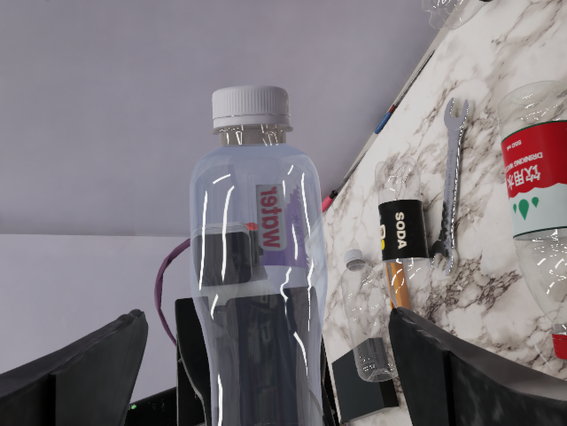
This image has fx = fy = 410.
The plastic soda bottle near (396, 216) is more remote from the camera than the clear plastic bottle near (268, 327) by 39.5 cm.
The actual distance between pixel (59, 201) and the silver wrench near (449, 203) is close to 73.7 cm.
The silver wrench near (449, 203) lies at roughly 51.3 cm from the camera.
The depth of pixel (33, 69) is 56.4 cm.
Pixel (59, 201) is at a depth of 83.6 cm.
